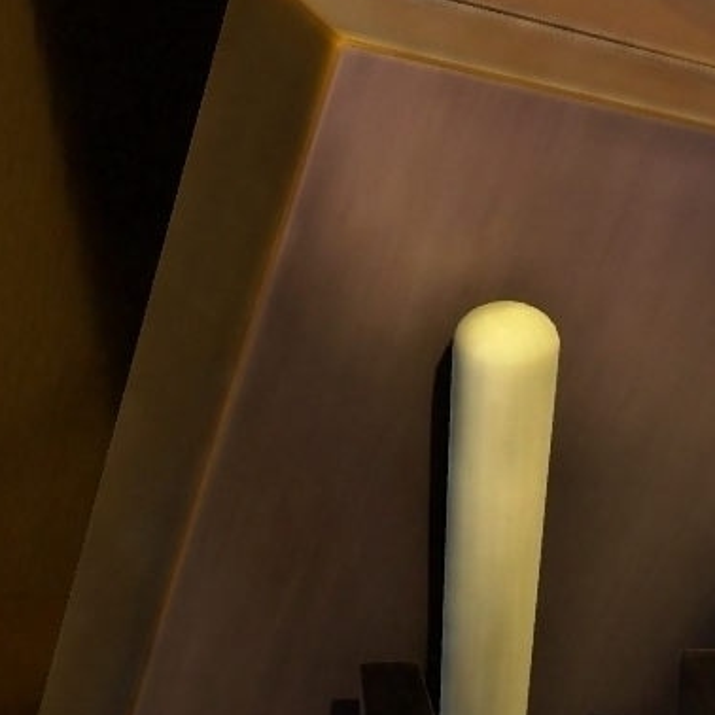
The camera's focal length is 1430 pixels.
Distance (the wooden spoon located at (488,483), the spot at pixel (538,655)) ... 0.045 metres
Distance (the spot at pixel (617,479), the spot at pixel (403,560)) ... 0.029 metres
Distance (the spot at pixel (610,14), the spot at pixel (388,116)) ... 0.076 metres
